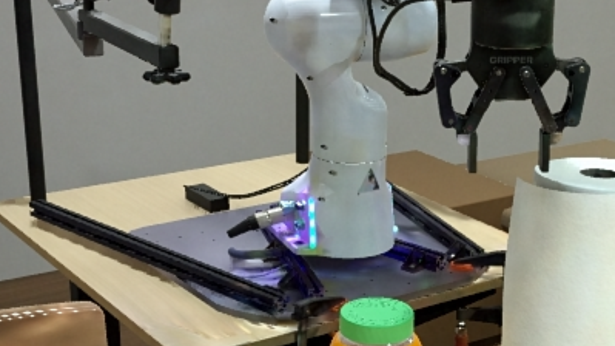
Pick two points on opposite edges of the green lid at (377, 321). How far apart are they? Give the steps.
Real size ≈ 6.9 cm
Edges: (339, 321), (412, 321)
Size in pixels = 412 − 339 = 73 px
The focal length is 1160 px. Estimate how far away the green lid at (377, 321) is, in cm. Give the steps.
Depth = focal length × real size ÷ size in pixels = 1160 × 6.9 ÷ 73 = 109.6 cm
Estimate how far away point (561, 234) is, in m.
1.131
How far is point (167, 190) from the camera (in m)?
2.157
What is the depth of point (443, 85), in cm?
104.4
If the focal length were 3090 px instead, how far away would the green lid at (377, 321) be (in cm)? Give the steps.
Depth = focal length × real size ÷ size in pixels = 3090 × 6.9 ÷ 73 = 292.1 cm
